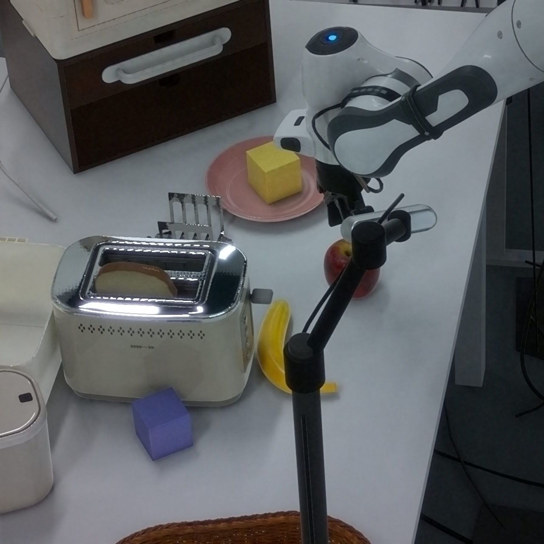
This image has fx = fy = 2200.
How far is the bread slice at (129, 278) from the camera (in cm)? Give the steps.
True span ≈ 9.9 cm
Edge pixels: (96, 277), (172, 281)
Span in the image = sqrt((172 - 96)^2 + (281 - 277)^2) = 76 px
Distance = focal length * true span / span in the image = 2200 * 9.9 / 76 = 286.6 cm
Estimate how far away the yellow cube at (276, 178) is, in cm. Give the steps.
True span ≈ 8.5 cm
Edge pixels: (264, 144), (284, 197)
Span in the image = sqrt((284 - 264)^2 + (197 - 144)^2) = 57 px
Distance = focal length * true span / span in the image = 2200 * 8.5 / 57 = 328.1 cm
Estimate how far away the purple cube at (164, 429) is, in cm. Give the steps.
True span ≈ 8.3 cm
Edge pixels: (151, 394), (173, 453)
Span in the image = sqrt((173 - 151)^2 + (453 - 394)^2) = 63 px
Distance = focal length * true span / span in the image = 2200 * 8.3 / 63 = 289.8 cm
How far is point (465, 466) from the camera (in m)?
3.867
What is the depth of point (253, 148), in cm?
326.3
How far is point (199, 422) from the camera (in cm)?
293.6
